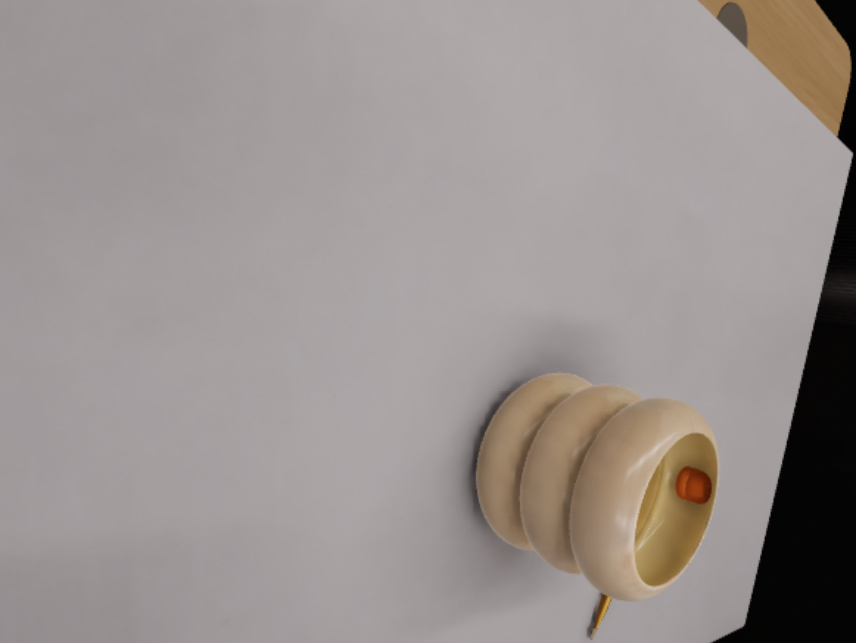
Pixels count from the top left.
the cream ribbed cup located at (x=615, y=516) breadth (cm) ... 13
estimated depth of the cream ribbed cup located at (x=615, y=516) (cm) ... 28
